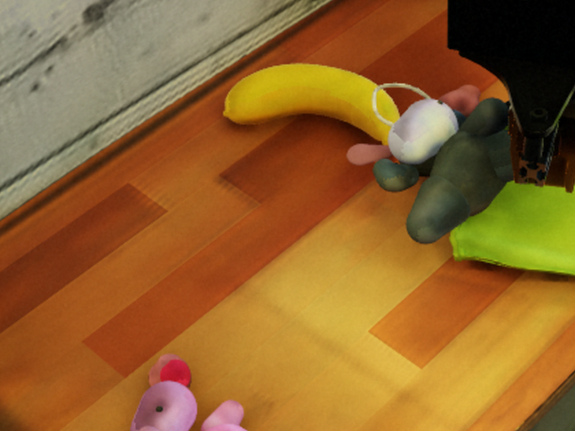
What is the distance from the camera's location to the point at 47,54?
526 mm

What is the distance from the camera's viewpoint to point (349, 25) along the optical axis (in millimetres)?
632

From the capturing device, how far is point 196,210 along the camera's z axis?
21.51 inches

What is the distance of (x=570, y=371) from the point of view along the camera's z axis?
1.521 ft

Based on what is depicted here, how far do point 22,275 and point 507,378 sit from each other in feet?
0.716

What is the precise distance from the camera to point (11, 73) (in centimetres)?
51.7

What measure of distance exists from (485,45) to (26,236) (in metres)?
0.239

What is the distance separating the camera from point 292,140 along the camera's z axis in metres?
0.573

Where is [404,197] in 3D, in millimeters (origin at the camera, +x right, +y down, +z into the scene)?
(54, -8, 539)

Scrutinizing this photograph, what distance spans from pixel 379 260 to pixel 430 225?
0.056 meters

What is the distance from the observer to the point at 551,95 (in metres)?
0.405

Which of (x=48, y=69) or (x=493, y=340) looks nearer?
(x=493, y=340)

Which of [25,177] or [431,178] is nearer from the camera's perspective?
[431,178]

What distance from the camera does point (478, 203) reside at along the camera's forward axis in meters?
0.472

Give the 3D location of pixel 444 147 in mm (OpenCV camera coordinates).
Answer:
(64, -28, 478)

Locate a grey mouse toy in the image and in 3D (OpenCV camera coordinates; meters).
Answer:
(459, 141), at (0.070, -0.030, 0.474)

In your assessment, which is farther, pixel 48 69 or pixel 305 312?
pixel 48 69

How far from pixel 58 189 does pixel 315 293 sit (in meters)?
0.142

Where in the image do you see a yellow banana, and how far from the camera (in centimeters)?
(273,95), 56.7 centimeters
